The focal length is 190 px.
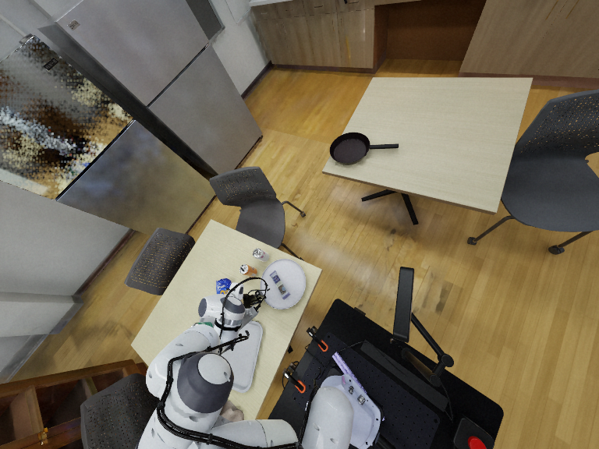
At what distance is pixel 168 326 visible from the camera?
1178 mm

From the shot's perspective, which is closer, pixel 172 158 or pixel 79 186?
pixel 79 186

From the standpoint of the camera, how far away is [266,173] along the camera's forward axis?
2.425 metres

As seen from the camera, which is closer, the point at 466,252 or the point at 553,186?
the point at 553,186

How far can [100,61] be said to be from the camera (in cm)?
131.2

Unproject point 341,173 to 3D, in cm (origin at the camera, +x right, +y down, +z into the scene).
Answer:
(26.6, -32.6, 124.1)

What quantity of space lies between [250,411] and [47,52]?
2.268m

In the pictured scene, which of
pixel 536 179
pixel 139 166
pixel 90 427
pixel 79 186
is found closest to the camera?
pixel 90 427

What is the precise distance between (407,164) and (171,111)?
1.983 m

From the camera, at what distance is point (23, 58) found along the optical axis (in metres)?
1.094

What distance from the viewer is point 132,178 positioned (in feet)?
5.568

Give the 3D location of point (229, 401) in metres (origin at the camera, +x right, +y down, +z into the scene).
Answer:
(-0.328, 0.834, 0.914)

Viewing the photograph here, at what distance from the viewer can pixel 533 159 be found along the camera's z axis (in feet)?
3.950

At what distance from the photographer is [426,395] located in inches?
28.02

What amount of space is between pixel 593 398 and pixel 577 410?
105 mm

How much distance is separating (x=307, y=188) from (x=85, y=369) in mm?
2395

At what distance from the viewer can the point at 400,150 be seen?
1.179 meters
